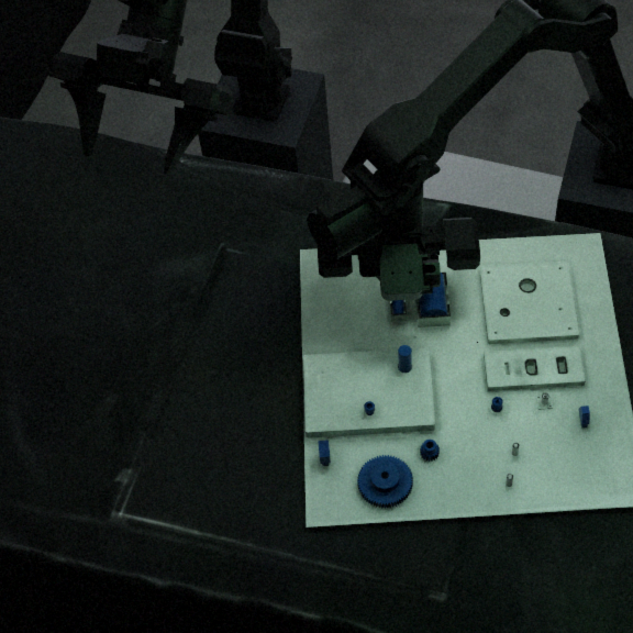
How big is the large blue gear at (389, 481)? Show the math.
True size: about 6.2 cm
Edge pixels: (357, 481), (412, 481)
Size in pixels = 412 - 357 = 55 px
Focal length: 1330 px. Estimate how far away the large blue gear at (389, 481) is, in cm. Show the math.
Distance = focal length * true size / size in pixels = 1330 * 6.2 / 55 = 149.9 cm
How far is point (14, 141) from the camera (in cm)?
180.3
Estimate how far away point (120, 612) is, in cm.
151.9
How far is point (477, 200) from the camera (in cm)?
241.1
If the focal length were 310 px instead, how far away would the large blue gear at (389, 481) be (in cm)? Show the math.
Distance = focal length * true size / size in pixels = 310 * 6.2 / 55 = 34.9 cm
